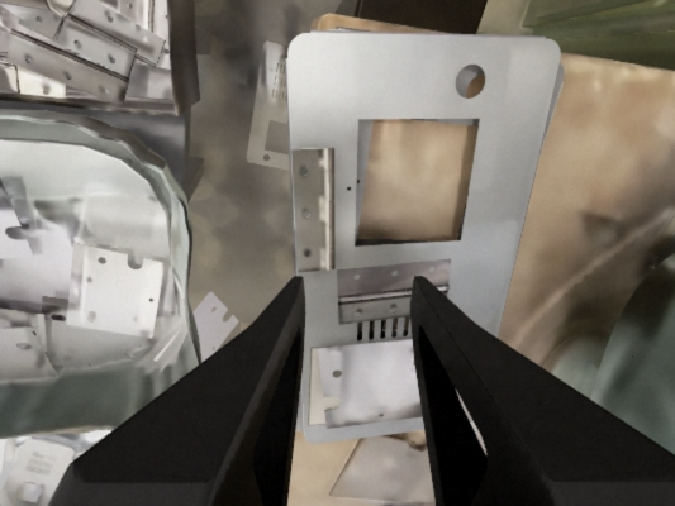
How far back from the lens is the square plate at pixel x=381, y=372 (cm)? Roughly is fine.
~28 centimeters

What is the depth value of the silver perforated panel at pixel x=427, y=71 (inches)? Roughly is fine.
~8 inches

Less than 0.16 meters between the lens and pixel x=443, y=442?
Yes

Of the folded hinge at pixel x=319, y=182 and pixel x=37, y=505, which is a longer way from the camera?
Pixel x=37, y=505

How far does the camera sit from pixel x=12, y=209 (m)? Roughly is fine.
~0.31 meters

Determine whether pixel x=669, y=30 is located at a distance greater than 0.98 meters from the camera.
No

